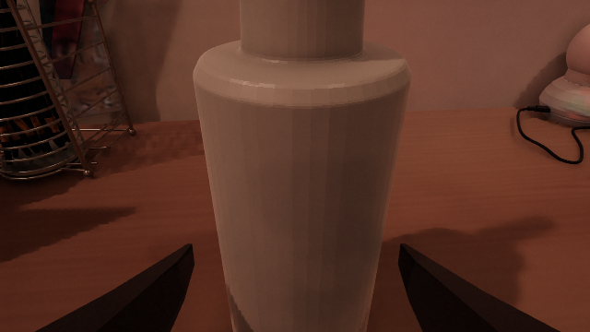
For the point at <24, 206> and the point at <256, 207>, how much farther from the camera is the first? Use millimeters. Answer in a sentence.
The extra depth of the point at <24, 206> over the point at <256, 207> is 166 millimeters.
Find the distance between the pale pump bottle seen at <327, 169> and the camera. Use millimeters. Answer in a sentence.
The camera is separated from the pale pump bottle seen at <327, 169> by 76 millimeters.
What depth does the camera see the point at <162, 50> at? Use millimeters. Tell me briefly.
The camera depth at the point at <162, 50> is 347 millimeters.
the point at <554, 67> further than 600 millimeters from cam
No
